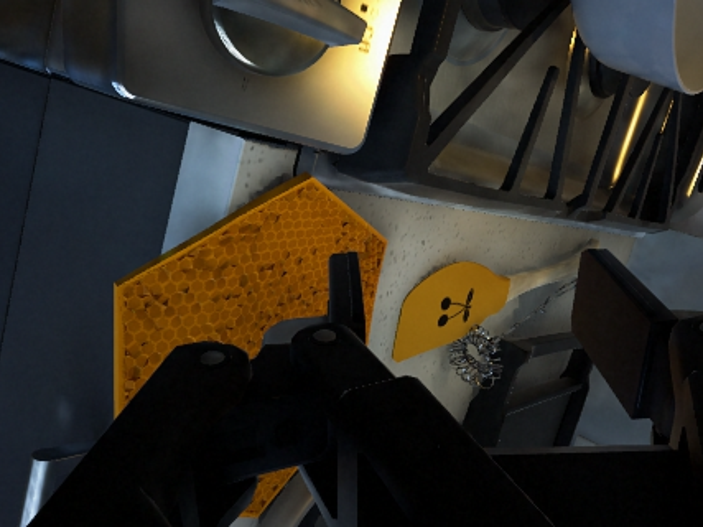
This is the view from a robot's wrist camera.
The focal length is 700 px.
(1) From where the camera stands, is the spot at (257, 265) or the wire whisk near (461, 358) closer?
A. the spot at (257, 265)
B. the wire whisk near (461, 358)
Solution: A
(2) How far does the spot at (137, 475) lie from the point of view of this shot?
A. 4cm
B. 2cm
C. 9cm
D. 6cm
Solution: C
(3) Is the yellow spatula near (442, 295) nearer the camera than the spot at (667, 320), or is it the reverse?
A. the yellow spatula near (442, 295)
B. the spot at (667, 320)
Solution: B
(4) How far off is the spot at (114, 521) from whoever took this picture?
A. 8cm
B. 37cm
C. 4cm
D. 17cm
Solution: A
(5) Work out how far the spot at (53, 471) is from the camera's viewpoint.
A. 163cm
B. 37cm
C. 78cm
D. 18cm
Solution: B
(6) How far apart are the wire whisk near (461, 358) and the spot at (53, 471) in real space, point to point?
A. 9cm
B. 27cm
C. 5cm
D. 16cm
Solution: B
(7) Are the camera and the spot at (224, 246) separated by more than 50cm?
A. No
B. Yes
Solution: A
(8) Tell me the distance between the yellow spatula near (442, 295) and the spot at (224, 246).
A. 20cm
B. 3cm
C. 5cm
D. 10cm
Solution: A
